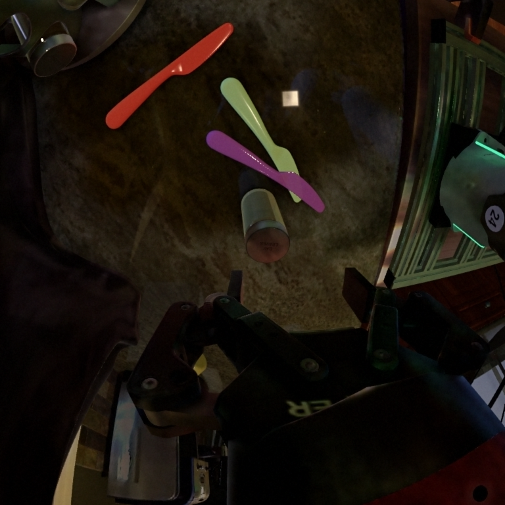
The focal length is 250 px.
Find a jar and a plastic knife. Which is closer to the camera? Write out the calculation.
Jar: pixel (253, 208), depth ≈ 26.5 cm
Plastic knife: pixel (116, 114), depth ≈ 22.1 cm
Compare the depths: 22.1 < 26.5
Closer: plastic knife
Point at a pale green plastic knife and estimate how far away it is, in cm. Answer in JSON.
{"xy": [245, 103], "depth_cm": 23.3}
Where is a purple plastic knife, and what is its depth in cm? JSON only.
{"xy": [310, 194], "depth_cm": 30.5}
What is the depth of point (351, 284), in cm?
15.2
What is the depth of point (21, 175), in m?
0.223
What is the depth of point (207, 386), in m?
0.645
